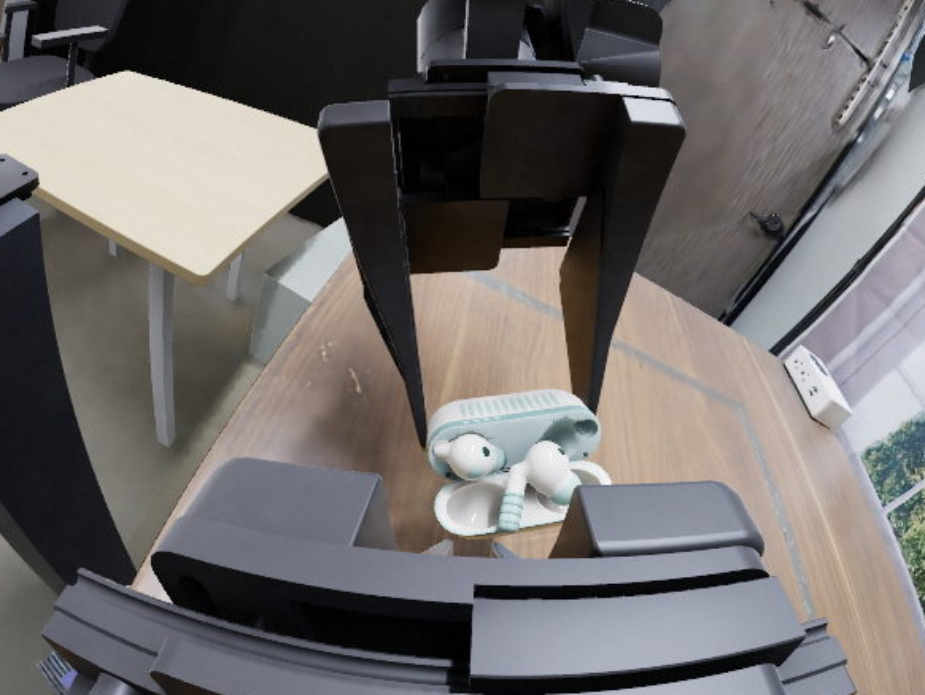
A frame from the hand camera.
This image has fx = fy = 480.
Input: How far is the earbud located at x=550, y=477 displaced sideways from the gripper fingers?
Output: 25 millimeters to the right
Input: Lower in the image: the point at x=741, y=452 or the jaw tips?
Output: the jaw tips
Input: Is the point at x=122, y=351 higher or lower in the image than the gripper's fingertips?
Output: higher
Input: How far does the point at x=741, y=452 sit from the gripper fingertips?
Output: 398 millimeters
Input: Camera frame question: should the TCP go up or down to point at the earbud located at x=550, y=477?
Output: up
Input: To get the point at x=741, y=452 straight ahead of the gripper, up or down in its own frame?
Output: down
